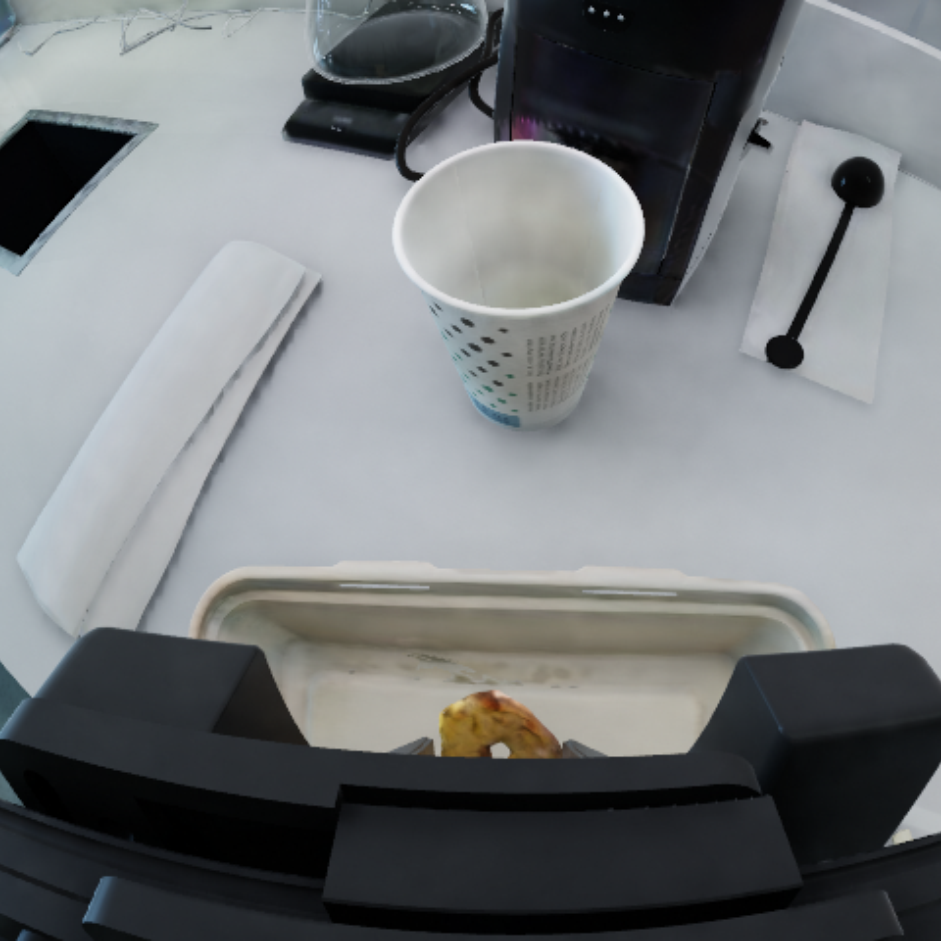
Vertically, in the tool's frame, how far is it from the tool tip's line to the black coffee scoop at (867,189)?
(A) down by 15.5 cm
(B) up by 15.5 cm
Answer: B
Measure how far the white patterned paper cup at (536,271) is from the gripper's fingertips.
(A) 10.2 cm
(B) 21.6 cm
(C) 4.8 cm
(D) 45.8 cm
Answer: B
Does the napkin at (800,249) appear on the left or right relative to the tool tip?
(A) right
(B) left
Answer: A
What vertical jog, in the gripper's frame, puts the fingertips in line with the napkin at (800,249)?
(A) down by 10.8 cm
(B) up by 10.8 cm
Answer: B
What left-right shift would put the TCP in line with the black coffee scoop at (867,189)?
(A) left by 24.5 cm
(B) right by 24.5 cm
Answer: B
what sideways move puts the gripper in line with the black cable at (400,157)?
(A) left by 6.3 cm
(B) right by 6.3 cm
Answer: A
